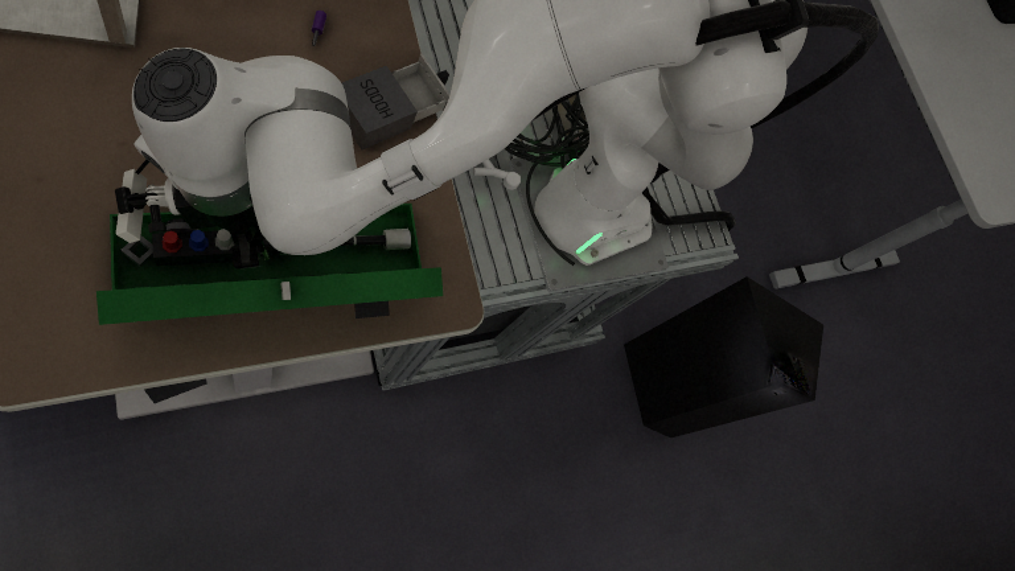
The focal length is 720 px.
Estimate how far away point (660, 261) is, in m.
1.32
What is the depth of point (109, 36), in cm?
96.7
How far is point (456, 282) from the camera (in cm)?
102.9
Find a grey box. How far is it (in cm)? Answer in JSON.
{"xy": [394, 93], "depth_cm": 104.2}
